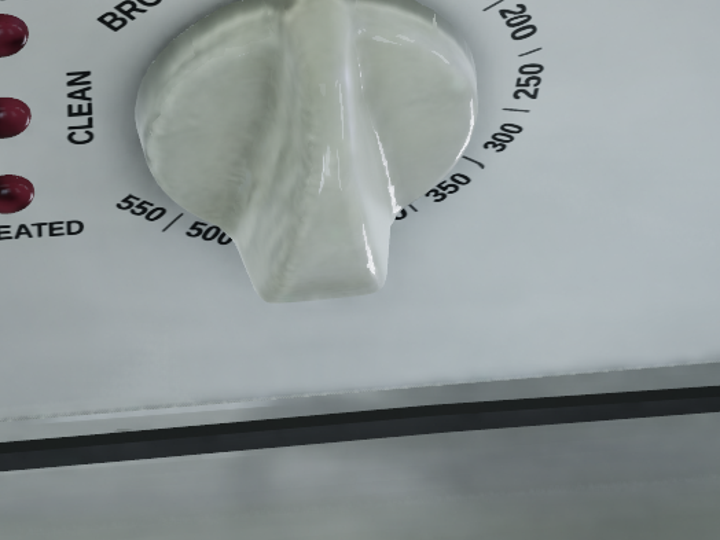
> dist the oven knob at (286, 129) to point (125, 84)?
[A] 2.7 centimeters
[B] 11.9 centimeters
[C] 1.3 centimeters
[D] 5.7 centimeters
[A] 2.7 centimeters
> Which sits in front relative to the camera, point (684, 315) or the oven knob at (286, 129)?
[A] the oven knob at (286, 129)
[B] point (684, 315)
[A] the oven knob at (286, 129)
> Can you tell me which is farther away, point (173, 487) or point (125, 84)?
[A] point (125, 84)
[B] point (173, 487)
[B] point (173, 487)
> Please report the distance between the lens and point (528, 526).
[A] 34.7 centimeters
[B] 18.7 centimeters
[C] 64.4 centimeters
[C] 64.4 centimeters
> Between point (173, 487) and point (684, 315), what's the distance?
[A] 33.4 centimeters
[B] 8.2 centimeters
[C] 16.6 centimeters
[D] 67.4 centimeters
[C] 16.6 centimeters
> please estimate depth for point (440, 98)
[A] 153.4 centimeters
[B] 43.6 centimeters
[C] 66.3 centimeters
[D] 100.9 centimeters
[B] 43.6 centimeters
